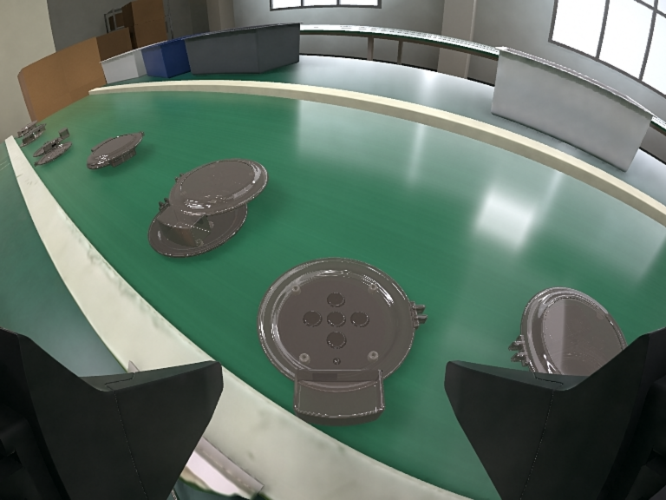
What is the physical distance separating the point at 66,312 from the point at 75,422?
0.639 ft

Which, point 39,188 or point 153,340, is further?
point 39,188

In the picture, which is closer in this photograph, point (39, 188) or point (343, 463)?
point (343, 463)

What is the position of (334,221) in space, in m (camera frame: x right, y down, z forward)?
(0.001, -0.023, 0.247)

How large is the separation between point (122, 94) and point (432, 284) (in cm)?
110.9

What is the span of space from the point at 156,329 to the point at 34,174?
0.478 m

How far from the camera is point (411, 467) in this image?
11.7 centimetres

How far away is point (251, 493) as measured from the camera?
9.2 cm

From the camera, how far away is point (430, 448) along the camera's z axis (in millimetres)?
123

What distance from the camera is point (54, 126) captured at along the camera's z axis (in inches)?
25.04

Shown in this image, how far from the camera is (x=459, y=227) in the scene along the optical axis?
0.795 ft

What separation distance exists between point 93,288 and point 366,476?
208 mm

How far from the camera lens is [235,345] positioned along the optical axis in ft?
0.544

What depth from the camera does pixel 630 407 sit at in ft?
0.085

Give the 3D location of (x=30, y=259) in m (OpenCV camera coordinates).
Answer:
(-0.299, 0.009, 0.194)

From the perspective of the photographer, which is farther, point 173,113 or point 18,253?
point 173,113

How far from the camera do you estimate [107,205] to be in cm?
27.4
